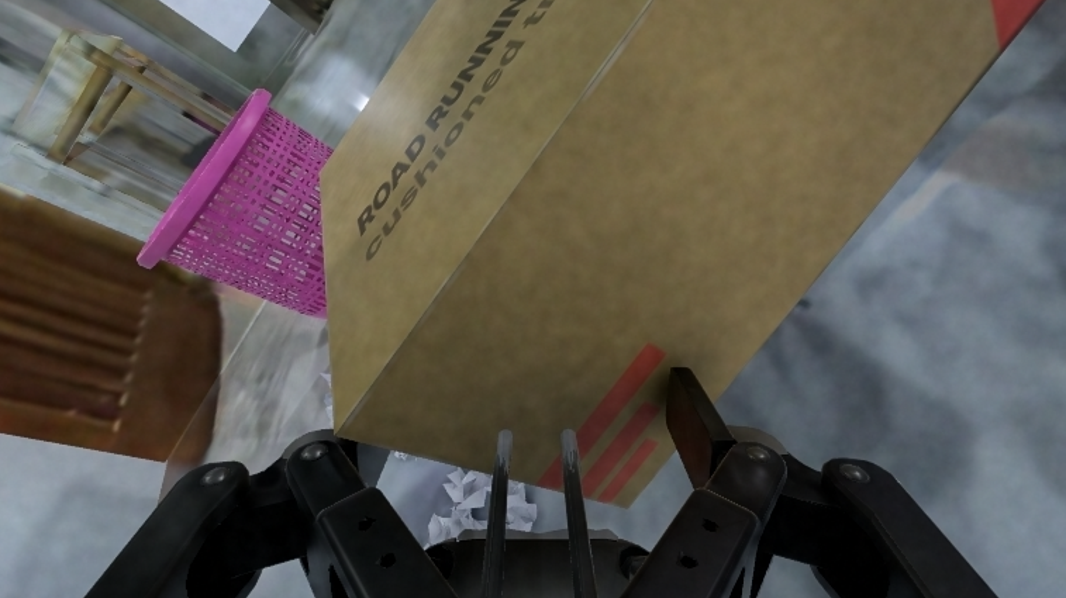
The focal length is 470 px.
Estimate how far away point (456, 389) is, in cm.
11.8
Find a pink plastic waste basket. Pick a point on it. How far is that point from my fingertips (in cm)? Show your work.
Where the fingertips would meet: at (533, 375), depth ≈ 16.5 cm
Pink plastic waste basket: at (171, 223), depth ≈ 62.0 cm
Ahead = object depth − fingertip depth = 62.0 − 16.5 = 45.5 cm
Right of the fingertips ≈ -47.1 cm
Down from the fingertips ≈ -6.6 cm
Distance = √(ahead² + right² + down²) = √(45.5² + (-47.1)² + (-6.6)²) = 65.8 cm
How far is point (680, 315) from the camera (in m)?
0.140
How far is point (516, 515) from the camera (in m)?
0.416
